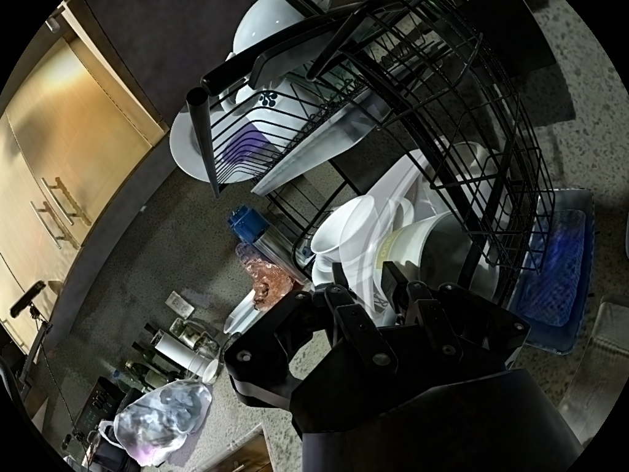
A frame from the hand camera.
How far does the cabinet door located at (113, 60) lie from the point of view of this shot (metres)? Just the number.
0.177

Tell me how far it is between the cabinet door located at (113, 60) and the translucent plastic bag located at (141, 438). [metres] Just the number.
0.764

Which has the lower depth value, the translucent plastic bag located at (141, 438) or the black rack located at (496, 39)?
black rack

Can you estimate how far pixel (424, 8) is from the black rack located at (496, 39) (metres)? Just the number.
0.103

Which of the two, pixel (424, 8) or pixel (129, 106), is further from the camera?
pixel (129, 106)

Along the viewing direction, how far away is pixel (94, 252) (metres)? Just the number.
0.567

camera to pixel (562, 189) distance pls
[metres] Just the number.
0.161

